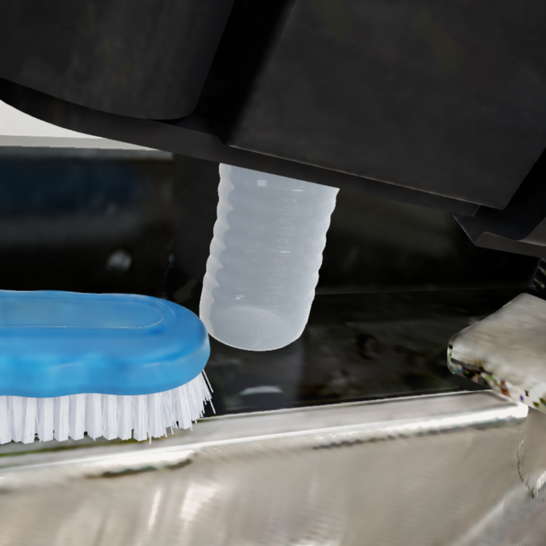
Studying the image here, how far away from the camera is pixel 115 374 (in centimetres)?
24.0

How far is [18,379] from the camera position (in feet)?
0.760

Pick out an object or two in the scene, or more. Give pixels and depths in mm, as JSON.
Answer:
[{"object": "blue scrubbing brush", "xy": [80, 346], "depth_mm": 242}]

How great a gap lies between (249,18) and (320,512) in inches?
9.44

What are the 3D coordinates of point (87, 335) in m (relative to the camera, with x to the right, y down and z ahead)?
(-0.073, 0.025, 0.247)

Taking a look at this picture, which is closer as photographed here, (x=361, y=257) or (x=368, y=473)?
(x=368, y=473)

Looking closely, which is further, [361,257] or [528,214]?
[361,257]

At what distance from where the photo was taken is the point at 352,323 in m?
0.384

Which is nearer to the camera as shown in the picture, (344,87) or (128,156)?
(344,87)

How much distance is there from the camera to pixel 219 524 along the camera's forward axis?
0.935 ft

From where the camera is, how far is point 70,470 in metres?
0.247

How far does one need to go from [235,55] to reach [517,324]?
0.274 meters

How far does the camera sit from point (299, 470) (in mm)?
289

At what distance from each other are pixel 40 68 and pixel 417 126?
91mm

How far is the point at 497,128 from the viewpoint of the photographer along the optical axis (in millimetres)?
173

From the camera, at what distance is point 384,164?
0.164 metres

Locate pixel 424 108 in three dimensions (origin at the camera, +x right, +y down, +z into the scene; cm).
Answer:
(3.8, -4.1, 15.8)

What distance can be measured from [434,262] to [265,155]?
0.302 m
